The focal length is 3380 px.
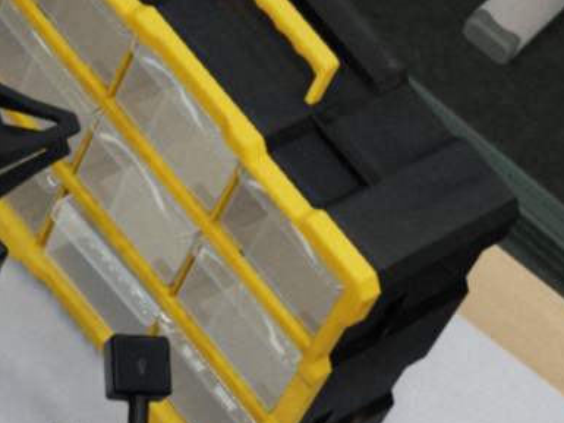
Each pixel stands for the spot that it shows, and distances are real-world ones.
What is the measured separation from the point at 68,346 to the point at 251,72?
31.7cm

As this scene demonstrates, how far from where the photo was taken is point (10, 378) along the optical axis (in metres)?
2.496

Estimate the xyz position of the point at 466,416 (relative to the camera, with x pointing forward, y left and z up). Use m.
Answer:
(2.613, -0.143, -0.159)

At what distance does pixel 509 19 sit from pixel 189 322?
1.388 meters

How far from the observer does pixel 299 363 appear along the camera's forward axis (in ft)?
7.650

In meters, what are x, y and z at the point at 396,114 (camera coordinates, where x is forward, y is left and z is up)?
(2.355, -0.080, 0.067)

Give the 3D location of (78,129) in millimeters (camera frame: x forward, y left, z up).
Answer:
(2295, 138, 56)

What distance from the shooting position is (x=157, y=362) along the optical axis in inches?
89.49

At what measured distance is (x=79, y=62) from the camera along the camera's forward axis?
94.81 inches

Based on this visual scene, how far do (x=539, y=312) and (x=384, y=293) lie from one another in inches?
18.72

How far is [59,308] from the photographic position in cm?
254.7

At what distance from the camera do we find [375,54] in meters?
2.371

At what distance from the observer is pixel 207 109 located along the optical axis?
2.305 m

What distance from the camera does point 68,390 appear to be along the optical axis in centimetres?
250.6

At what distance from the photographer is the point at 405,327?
2.379m
